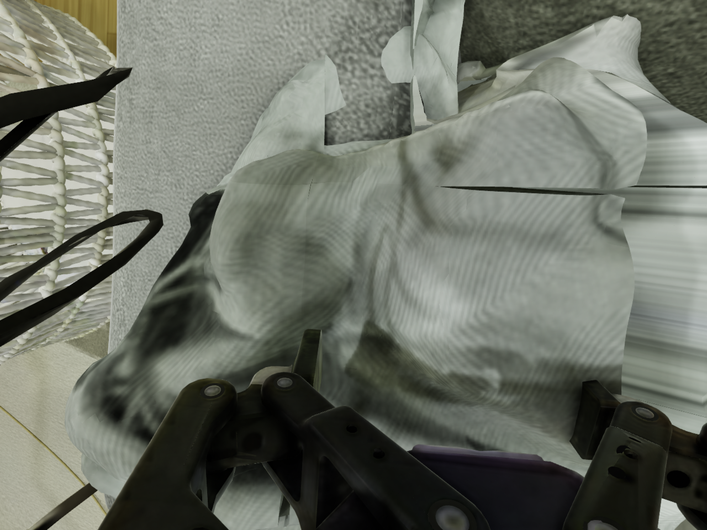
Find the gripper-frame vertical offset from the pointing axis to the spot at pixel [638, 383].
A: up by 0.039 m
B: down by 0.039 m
B

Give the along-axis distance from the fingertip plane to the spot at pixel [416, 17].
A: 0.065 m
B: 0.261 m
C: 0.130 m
C

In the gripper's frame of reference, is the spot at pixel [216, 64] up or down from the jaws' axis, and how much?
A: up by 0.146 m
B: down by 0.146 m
A

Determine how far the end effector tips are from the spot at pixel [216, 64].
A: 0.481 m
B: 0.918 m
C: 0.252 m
C

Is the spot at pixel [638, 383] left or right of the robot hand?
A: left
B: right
B

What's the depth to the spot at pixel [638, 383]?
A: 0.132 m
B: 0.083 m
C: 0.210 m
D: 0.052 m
C

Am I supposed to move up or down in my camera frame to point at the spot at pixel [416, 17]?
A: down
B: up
B

